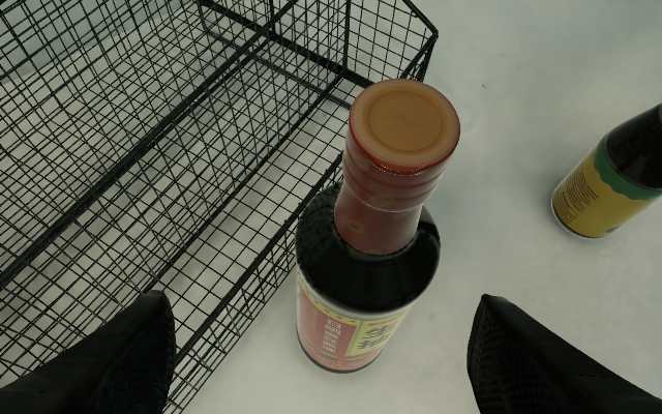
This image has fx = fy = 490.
The spot at 360,384 is at a depth of 33.5 cm.
The black wire rack near 123,165 is at a depth of 22.7 cm.
The spot at 434,105 is at a depth of 13.7 cm.
The spot at 275,229 is at a depth of 38.6 cm.
